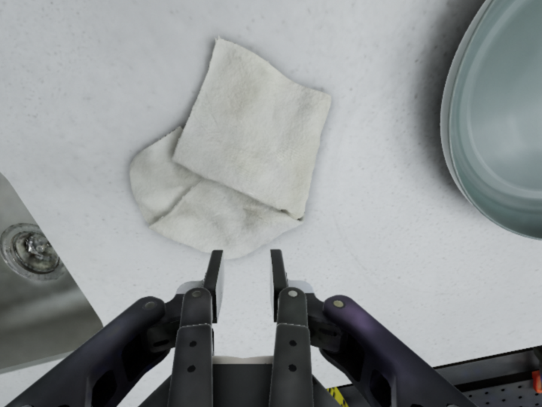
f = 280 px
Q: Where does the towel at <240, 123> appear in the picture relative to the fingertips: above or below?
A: Above
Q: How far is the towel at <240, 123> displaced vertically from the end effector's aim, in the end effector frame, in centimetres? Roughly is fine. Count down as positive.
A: -7
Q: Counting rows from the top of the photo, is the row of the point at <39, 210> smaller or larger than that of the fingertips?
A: Smaller
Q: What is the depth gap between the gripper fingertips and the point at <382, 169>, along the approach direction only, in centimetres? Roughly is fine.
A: 11
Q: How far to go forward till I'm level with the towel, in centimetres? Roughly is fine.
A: 11
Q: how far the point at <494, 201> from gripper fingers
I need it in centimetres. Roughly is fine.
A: 25
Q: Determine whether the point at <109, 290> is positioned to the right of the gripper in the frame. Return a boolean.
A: False
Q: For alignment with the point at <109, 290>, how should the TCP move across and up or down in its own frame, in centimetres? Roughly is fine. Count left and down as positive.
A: [16, 12]
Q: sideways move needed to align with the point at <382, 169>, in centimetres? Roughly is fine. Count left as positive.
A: -13
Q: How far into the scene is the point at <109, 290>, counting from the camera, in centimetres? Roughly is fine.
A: 32
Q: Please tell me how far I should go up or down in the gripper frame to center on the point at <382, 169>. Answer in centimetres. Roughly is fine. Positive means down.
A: -3
